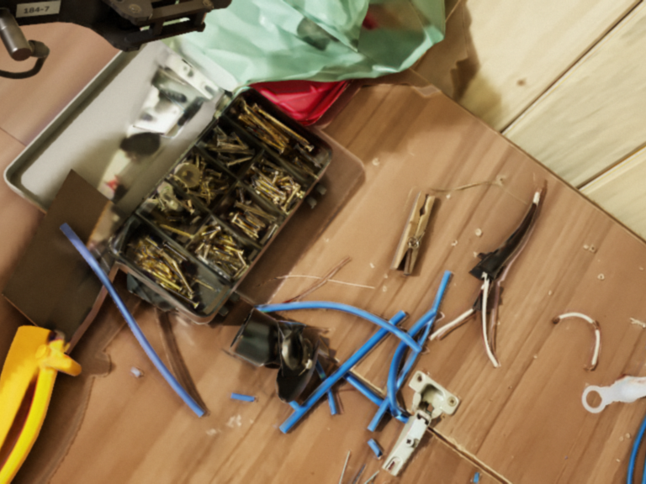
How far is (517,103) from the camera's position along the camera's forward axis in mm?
634

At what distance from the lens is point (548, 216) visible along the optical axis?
63.2 cm

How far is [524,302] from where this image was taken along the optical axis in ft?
1.996

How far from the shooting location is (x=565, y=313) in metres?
0.609

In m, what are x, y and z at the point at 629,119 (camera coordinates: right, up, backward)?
(0.250, 0.100, -0.577)

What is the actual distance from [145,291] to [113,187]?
84 millimetres

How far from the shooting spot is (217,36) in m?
0.583

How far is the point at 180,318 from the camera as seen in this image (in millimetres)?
550

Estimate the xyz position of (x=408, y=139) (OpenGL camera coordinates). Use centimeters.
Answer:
(7.4, 8.9, -62.3)

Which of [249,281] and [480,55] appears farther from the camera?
[480,55]

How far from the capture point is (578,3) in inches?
20.08

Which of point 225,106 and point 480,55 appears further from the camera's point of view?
point 480,55

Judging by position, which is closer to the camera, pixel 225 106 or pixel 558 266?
pixel 225 106

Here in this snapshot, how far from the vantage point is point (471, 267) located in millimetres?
606

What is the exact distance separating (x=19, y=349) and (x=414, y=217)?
30.8 cm

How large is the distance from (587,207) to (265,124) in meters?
0.300

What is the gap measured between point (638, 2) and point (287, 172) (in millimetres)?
279
